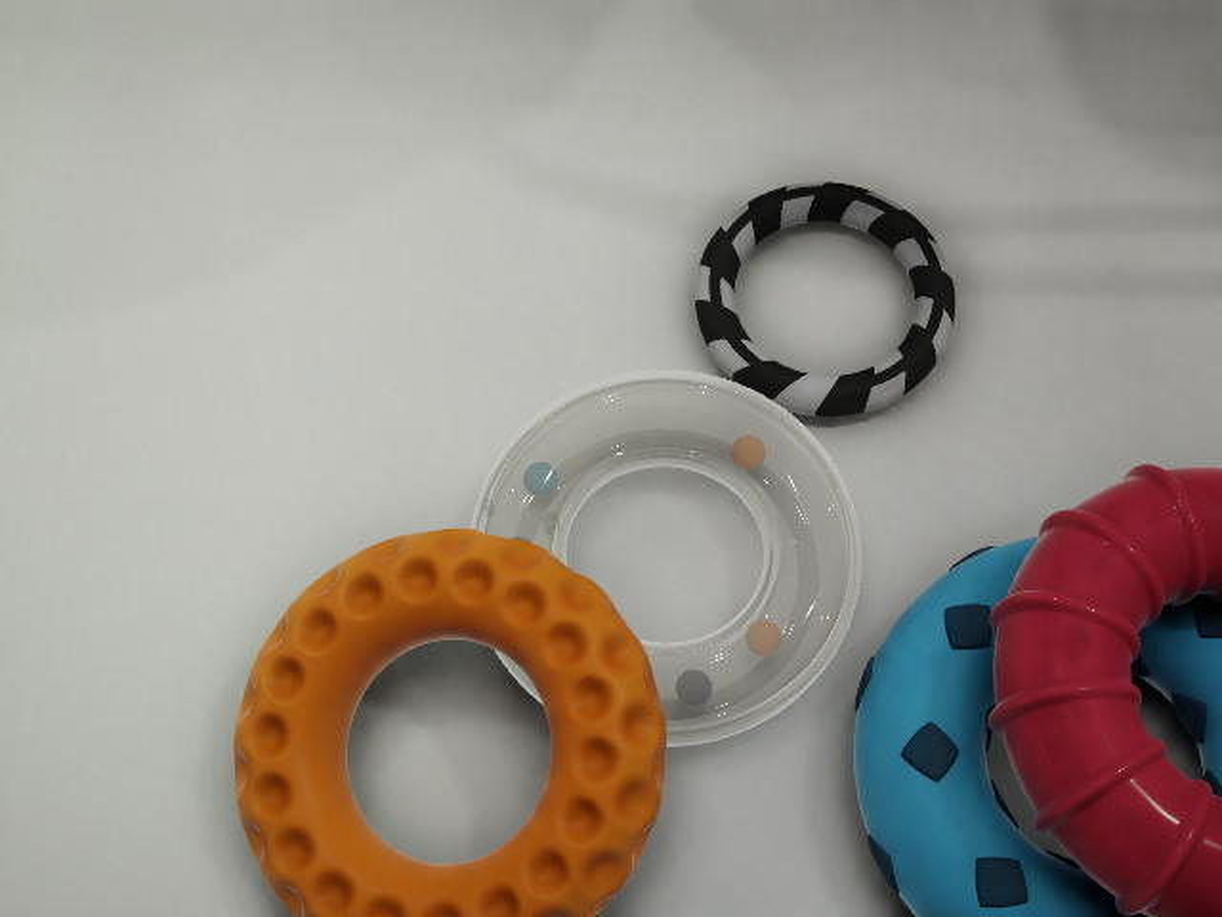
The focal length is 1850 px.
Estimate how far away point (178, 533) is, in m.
0.411
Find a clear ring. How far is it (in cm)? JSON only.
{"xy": [806, 637], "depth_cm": 37.9}
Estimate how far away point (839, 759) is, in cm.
39.0
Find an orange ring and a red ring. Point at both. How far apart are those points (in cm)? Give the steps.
Orange ring: pixel (359, 879), depth ≈ 35.6 cm
Red ring: pixel (1068, 721), depth ≈ 33.2 cm
Difference across the image ≈ 13.5 cm
Depth difference = 35.6 - 33.2 = 2.4 cm
Distance = sqrt(difference across the image^2 + depth difference^2) = sqrt(13.5^2 + 2.4^2) = 13.7 cm
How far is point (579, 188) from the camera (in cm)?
44.7
